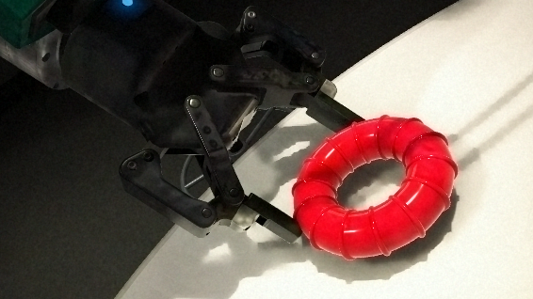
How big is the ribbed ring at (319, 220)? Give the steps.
Physical span ≈ 9.0 cm
Edge pixels: (299, 226), (448, 148)
Span in pixels = √((448 - 299)² + (226 - 148)²) = 168 px
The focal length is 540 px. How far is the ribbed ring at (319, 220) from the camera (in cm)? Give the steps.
Depth = focal length · physical span / span in pixels = 540 · 9.0 / 168 = 28.9 cm
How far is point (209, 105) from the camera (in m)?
0.314
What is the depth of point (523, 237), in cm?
26.2
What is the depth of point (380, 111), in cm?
37.5
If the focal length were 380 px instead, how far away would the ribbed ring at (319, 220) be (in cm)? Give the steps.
Depth = focal length · physical span / span in pixels = 380 · 9.0 / 168 = 20.4 cm
